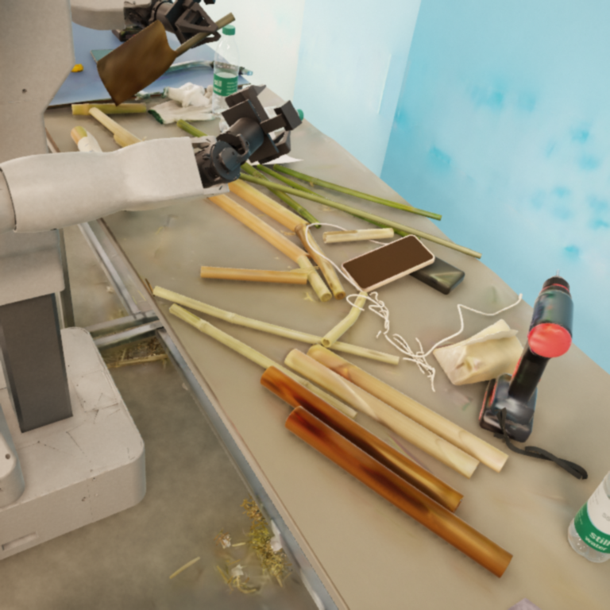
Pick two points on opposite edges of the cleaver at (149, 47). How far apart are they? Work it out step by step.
Real span ~ 9.9 cm
Opposite edges: (139, 32), (165, 71)
Apparent span = sqrt((165 - 139)**2 + (71 - 32)**2) = 47 px
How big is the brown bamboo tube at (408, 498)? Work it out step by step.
Real span ~ 33.6 cm
Opposite edges: (289, 415), (506, 567)
Apparent span = sqrt((506 - 289)**2 + (567 - 415)**2) = 265 px
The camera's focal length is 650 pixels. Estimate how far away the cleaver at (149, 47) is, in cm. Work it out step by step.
Depth = focal length * real span / apparent span = 650 * 9.9 / 47 = 136.9 cm
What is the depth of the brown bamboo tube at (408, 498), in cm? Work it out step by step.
Depth = focal length * real span / apparent span = 650 * 33.6 / 265 = 82.4 cm
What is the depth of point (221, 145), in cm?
103.2
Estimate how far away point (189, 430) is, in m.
1.91
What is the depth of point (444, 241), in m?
1.31
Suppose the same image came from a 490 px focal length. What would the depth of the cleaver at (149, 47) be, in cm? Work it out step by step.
Depth = focal length * real span / apparent span = 490 * 9.9 / 47 = 103.2 cm
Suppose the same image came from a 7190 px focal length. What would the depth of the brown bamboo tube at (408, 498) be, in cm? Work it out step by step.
Depth = focal length * real span / apparent span = 7190 * 33.6 / 265 = 911.6 cm
